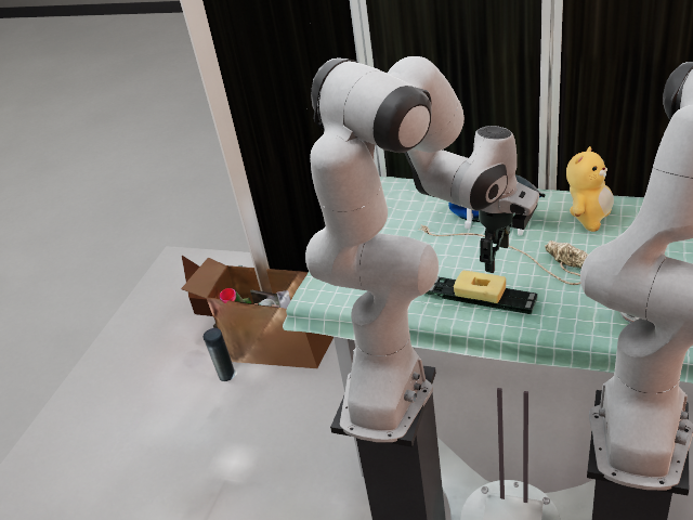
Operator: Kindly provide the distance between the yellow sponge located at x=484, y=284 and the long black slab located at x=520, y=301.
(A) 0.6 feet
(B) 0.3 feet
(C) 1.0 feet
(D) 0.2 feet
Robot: B
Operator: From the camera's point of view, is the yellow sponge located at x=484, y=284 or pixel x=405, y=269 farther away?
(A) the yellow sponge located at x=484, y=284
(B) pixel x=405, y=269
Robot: A
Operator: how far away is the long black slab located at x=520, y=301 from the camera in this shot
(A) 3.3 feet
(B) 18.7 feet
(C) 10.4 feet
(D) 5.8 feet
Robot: D
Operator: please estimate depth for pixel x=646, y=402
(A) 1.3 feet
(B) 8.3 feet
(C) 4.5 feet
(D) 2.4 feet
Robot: C
